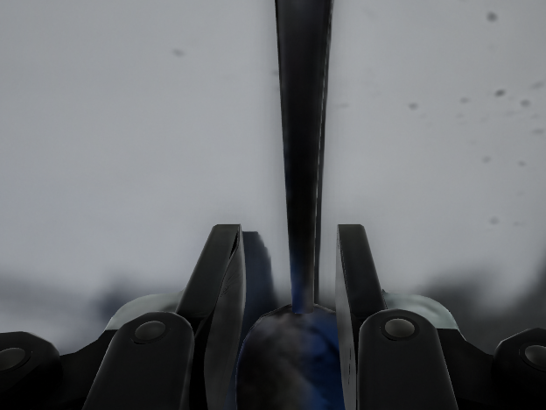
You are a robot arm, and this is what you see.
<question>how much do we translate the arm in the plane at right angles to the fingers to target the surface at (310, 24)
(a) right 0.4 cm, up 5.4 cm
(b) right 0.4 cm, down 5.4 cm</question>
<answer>(a) right 0.4 cm, up 5.4 cm</answer>
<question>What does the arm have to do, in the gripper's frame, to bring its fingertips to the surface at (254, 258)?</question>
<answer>Left 1.1 cm, down 0.8 cm, forward 1.4 cm.</answer>
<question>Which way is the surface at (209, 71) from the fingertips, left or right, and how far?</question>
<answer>Left 2.0 cm.</answer>
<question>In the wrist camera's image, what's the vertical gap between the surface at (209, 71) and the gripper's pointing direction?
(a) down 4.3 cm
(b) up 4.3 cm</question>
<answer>(b) up 4.3 cm</answer>
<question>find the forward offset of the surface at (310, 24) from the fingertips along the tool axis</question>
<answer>1.0 cm.</answer>
